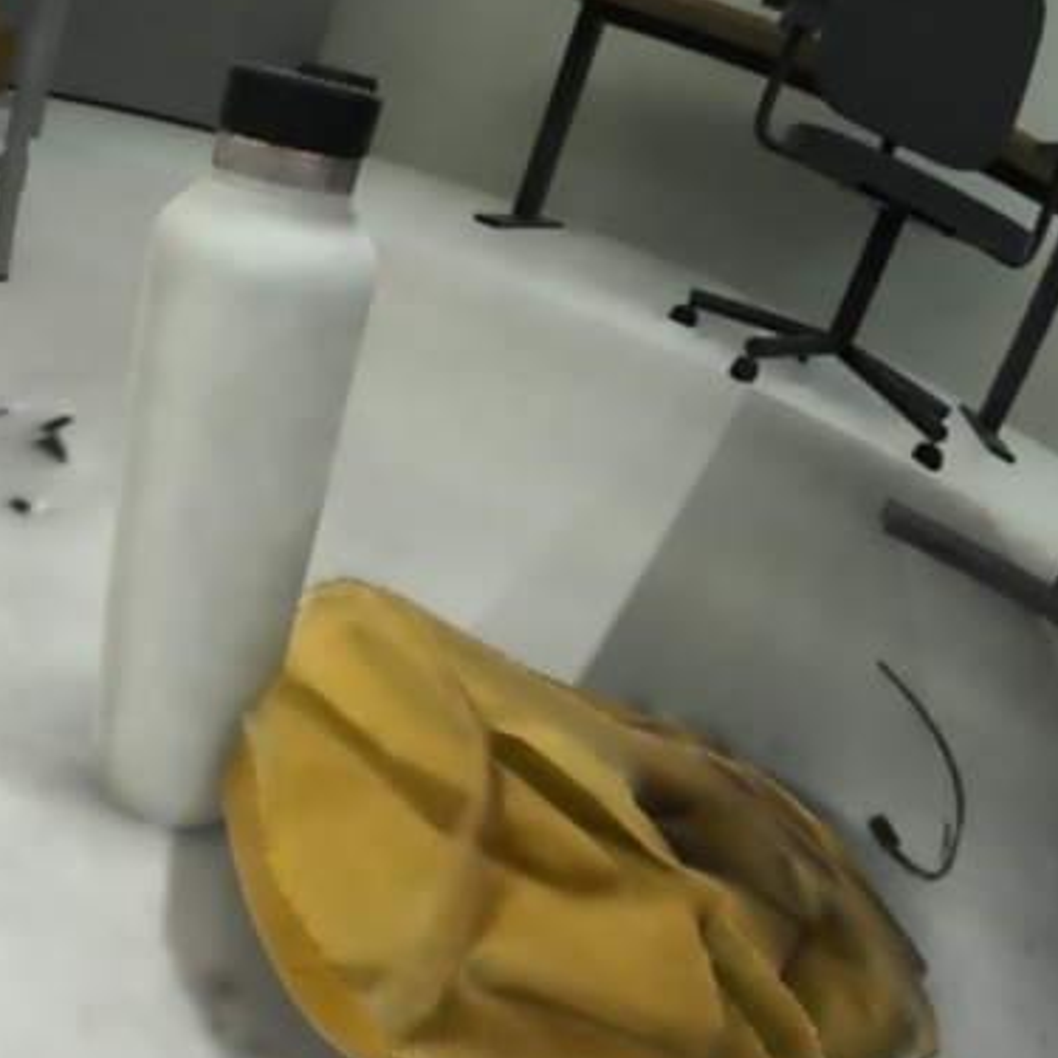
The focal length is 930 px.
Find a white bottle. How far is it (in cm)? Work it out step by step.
Location: (227, 562)
Opposite edges: (127, 417), (332, 466)
Apparent size = sqrt((332 - 127)^2 + (466 - 417)^2) = 211 px
Actual size ≈ 6.9 cm
Distance from the camera = focal length * actual size / apparent size = 930 * 6.9 / 211 = 30.4 cm
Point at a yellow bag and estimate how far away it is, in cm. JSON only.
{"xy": [653, 926], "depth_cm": 29.0}
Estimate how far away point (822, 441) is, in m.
1.301
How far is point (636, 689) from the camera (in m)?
0.554
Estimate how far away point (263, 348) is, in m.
0.255
